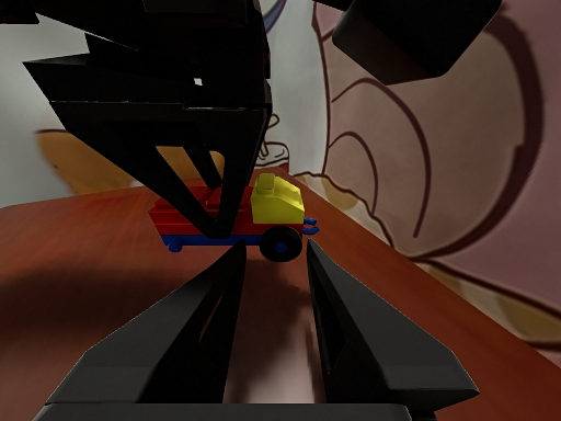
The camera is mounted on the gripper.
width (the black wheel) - 2.7 centimetres
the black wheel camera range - 9.9 centimetres
